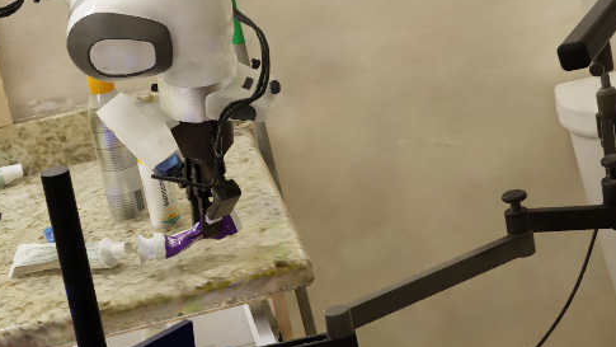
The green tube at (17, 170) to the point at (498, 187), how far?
Approx. 0.72 meters
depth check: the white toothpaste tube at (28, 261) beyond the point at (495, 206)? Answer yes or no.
No
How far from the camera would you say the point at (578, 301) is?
Approx. 2.72 meters
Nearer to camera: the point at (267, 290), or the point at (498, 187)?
The point at (267, 290)
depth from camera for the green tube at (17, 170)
Approx. 2.46 meters
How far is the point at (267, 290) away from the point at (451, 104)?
Approx. 0.68 meters
